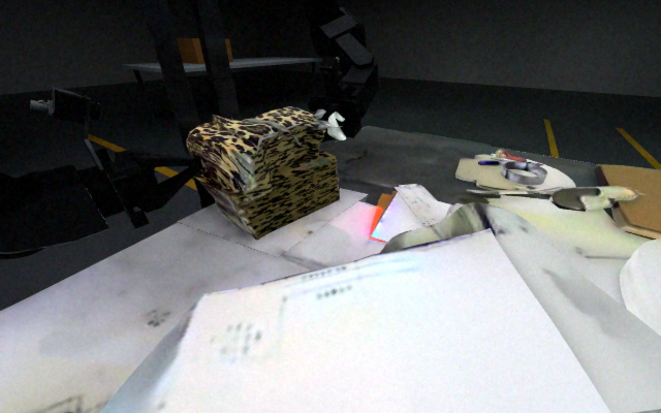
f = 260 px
1. What's the distance to the wavy off-white strip at (516, 191) from the camera position? Answer in a sentence.
From the viewpoint of this photo, the wavy off-white strip at (516, 191) is 51 cm away.
2. How far into the scene is the white paper sheet at (293, 232), counting from the camera? Answer in a sentence.
Along the camera's viewing axis, the white paper sheet at (293, 232) is 41 cm out.
3. distance from camera to point (551, 273)? Answer in a sentence.
Point (551, 273) lies at roughly 16 cm from the camera.
4. Need depth of point (298, 386) from the camera. Answer in a sentence.
The z-distance from the camera to point (298, 386) is 12 cm.
5. How far is point (485, 345) from me, looking through this camera? Answer in a sentence.
Point (485, 345) lies at roughly 13 cm from the camera.
